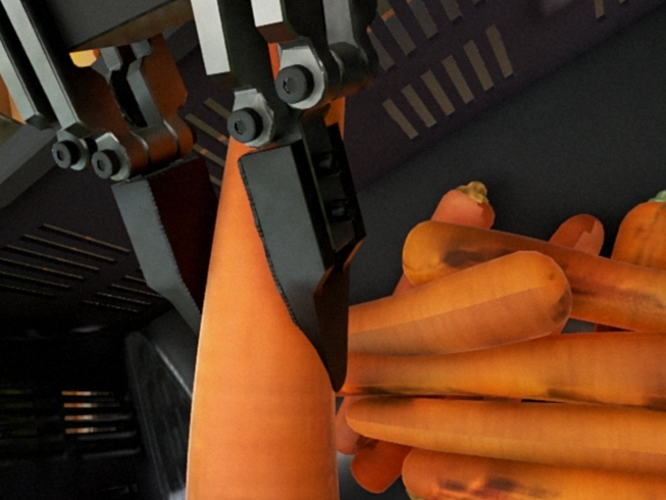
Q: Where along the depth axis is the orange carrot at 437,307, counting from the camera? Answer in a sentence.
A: The camera's distance to the orange carrot at 437,307 comes out to 11.9 in.
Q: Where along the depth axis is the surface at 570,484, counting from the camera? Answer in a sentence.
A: The camera's distance to the surface at 570,484 comes out to 11.3 in.
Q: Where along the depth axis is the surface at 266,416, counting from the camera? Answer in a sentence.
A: The camera's distance to the surface at 266,416 comes out to 4.8 in.
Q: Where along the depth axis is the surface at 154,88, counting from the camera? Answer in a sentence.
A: The camera's distance to the surface at 154,88 comes out to 5.5 in.
